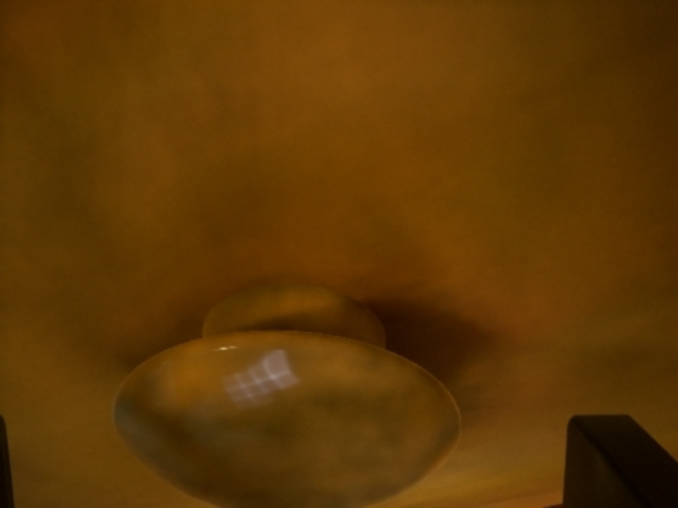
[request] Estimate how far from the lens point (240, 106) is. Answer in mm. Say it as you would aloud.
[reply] seventy millimetres
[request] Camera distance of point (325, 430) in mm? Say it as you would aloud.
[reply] seventy-nine millimetres
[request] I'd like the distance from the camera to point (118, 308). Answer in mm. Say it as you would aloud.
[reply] ninety-seven millimetres
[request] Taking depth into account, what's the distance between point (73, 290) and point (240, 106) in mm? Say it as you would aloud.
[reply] forty-one millimetres
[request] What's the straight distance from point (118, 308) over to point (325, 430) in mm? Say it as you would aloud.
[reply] thirty-seven millimetres
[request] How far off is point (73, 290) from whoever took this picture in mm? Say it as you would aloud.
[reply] ninety-four millimetres
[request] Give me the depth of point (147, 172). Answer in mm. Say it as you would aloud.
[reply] seventy-eight millimetres
